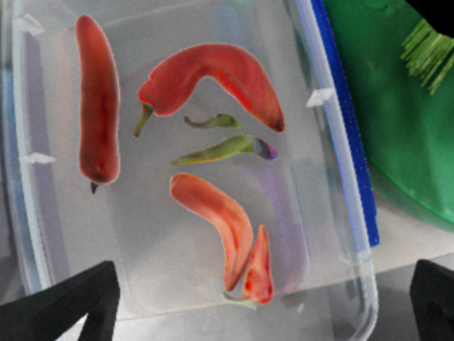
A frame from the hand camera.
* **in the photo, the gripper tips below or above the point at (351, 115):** below
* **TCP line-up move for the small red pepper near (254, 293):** 0.2 centimeters to the left; 14.5 centimeters down
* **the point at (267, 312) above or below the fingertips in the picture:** below
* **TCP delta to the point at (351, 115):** 7.3 centimeters to the right; 0.2 centimeters up; 19.3 centimeters forward
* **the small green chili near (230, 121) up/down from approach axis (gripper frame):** 1.8 centimeters down
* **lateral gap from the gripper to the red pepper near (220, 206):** 3.1 centimeters to the left
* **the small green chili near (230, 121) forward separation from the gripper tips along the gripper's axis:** 24.6 centimeters
